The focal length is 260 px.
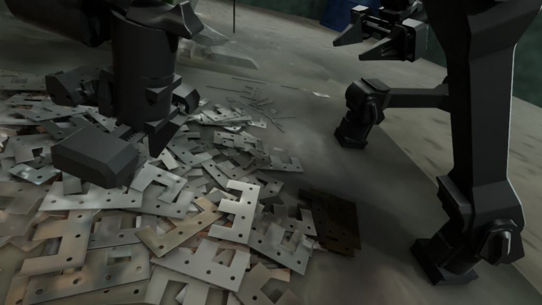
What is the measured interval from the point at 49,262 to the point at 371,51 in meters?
0.522

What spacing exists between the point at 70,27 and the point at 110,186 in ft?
0.457

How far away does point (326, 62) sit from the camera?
1394 millimetres

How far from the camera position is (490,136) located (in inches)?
9.84

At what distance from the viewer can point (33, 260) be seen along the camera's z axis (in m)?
0.248

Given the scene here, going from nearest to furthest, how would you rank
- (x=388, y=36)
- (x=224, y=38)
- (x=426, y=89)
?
(x=388, y=36) < (x=426, y=89) < (x=224, y=38)

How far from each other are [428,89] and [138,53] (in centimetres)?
64.7

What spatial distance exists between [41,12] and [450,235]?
1.647 ft

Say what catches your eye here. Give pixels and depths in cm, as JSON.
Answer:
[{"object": "piled hinge leaf", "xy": [127, 290], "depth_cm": 25.8}, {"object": "grey hinge leaf", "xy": [149, 177], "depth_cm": 36.2}]

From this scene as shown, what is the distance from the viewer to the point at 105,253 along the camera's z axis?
0.915 feet

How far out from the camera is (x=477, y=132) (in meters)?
0.249

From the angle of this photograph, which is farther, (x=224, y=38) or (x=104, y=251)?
(x=224, y=38)

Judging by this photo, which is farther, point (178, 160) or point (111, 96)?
point (178, 160)

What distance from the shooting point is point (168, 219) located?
329 mm

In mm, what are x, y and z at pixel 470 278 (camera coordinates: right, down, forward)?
(276, 174, 359)

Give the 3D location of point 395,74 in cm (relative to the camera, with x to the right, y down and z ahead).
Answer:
(75.6, -47.1, 156.9)

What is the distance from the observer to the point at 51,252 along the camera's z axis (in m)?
0.266

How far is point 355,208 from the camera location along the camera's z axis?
455 mm
